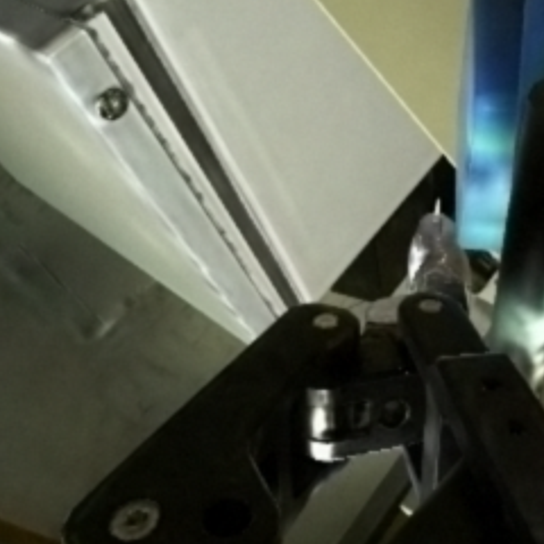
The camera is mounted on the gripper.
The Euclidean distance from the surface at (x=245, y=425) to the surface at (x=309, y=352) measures 1.8 cm.
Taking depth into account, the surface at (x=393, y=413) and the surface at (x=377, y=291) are 120.9 cm apart.
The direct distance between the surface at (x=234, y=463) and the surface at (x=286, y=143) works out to 49.4 cm.
